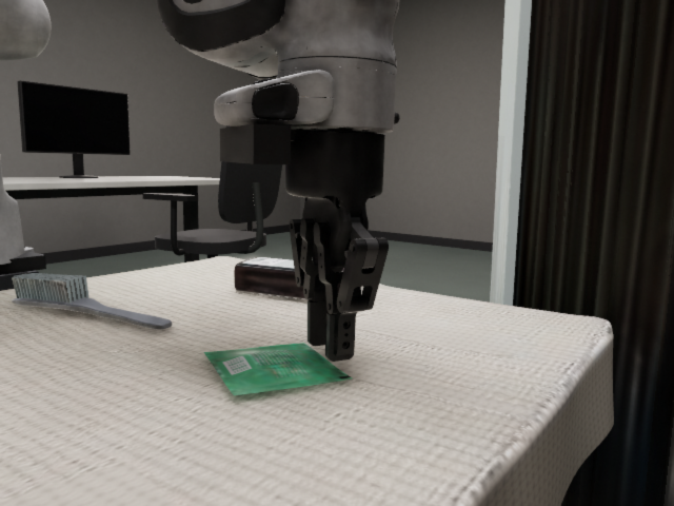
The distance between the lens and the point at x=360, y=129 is 39.0 centimetres.
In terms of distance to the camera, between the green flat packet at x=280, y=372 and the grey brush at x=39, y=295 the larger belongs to the grey brush.
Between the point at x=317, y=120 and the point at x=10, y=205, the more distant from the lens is the point at x=10, y=205.
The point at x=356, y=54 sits 37.3 centimetres from the camera.
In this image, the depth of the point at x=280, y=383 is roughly 39.4 centimetres.
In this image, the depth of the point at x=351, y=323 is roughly 42.2 centimetres.
